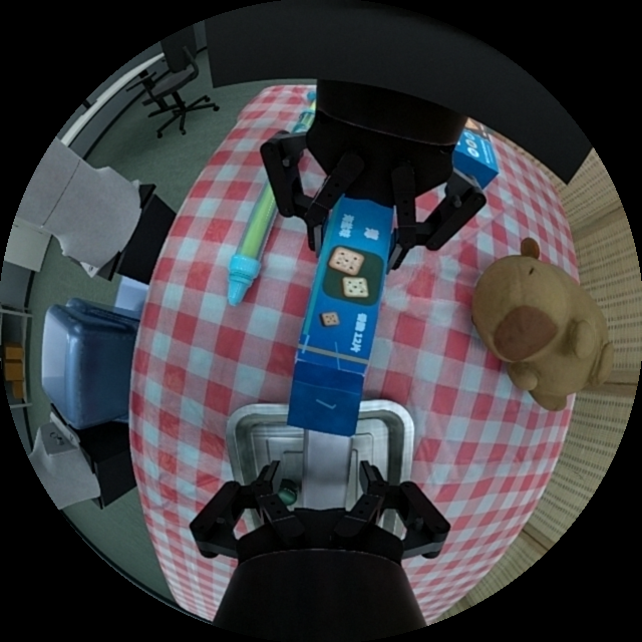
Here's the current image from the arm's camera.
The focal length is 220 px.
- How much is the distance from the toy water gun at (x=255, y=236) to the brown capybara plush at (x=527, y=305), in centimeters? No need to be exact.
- About 25 centimeters, straight-line.
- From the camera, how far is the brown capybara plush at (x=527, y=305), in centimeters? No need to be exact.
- The brown capybara plush at (x=527, y=305) sits about 12 centimeters away.
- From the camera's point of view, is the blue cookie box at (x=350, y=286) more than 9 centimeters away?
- yes
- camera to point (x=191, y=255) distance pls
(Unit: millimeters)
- About 227 millimeters.
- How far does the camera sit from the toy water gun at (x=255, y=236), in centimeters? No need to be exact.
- I'd estimate 20 centimeters.
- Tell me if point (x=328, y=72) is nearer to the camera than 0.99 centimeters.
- no
